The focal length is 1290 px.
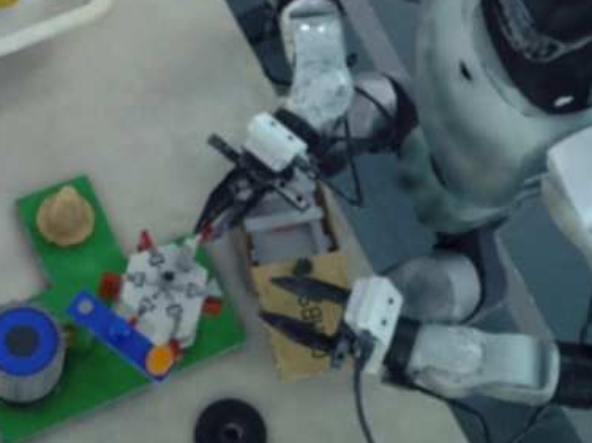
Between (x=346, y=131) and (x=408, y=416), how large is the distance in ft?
0.97

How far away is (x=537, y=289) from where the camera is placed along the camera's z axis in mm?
2229

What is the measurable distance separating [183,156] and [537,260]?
1062 millimetres

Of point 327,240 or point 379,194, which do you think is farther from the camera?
point 379,194

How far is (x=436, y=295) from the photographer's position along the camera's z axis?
1.46 m

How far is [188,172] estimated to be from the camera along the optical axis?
1.34 meters

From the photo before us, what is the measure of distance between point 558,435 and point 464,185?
988 mm

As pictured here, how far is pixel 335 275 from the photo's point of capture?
127.9cm

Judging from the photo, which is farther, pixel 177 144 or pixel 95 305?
pixel 177 144

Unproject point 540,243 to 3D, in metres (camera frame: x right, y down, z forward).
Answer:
(0.430, 0.039, 2.259)

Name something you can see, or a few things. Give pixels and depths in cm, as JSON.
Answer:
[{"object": "model machine", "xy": [49, 338], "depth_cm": 112.6}]

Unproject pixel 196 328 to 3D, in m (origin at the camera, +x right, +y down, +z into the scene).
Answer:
(-0.098, 0.106, 1.270)

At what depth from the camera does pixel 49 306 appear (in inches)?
49.15

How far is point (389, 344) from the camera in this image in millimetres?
1127

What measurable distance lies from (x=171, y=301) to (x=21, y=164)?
0.25m

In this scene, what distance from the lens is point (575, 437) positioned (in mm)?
2156

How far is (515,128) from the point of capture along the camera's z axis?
3.670ft
